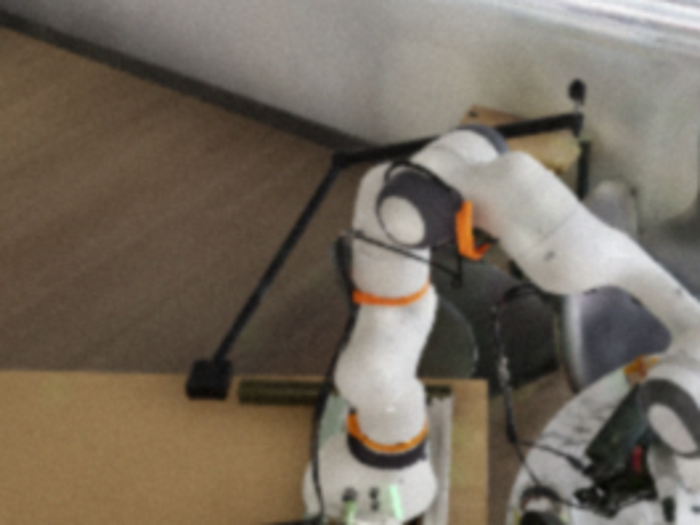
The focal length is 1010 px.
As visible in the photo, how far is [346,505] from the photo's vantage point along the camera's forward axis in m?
1.670

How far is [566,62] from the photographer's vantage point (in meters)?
3.155

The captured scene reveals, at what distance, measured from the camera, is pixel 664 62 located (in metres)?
2.928

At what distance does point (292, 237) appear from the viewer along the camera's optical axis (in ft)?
6.721

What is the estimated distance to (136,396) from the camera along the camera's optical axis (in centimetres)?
205.1

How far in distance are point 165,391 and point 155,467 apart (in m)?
0.196

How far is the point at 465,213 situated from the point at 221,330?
7.066 ft

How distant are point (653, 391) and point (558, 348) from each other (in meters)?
1.082

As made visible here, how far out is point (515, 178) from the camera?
1.214 meters

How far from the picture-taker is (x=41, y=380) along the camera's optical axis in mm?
2110

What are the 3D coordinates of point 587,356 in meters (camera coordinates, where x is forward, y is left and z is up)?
(2.386, -0.554, -0.215)

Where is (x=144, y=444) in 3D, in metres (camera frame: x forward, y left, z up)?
(1.949, 0.383, -0.335)

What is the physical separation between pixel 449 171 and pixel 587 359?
49.12 inches

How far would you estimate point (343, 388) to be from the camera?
58.23 inches

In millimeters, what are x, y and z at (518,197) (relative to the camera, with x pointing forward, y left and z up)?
(1211, -202, 79)

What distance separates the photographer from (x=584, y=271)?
47.77 inches
